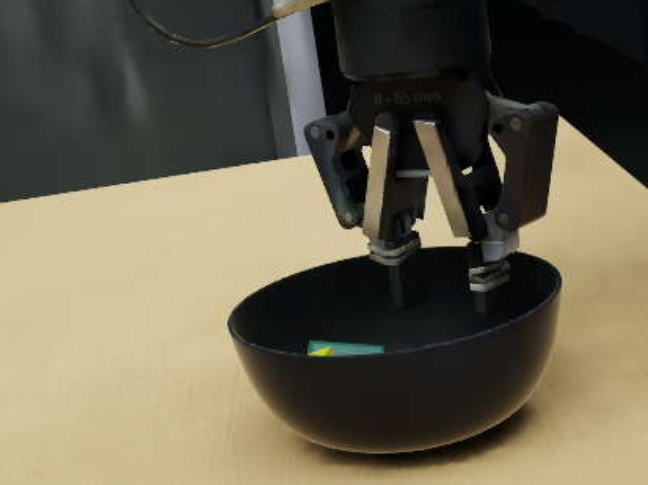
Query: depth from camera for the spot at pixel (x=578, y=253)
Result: 1009 mm
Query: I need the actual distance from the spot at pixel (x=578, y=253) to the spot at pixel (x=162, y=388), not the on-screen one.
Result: 314 mm
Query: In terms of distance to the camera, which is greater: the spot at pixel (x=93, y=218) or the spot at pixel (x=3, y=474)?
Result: The spot at pixel (x=93, y=218)
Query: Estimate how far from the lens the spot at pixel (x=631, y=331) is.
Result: 845 mm
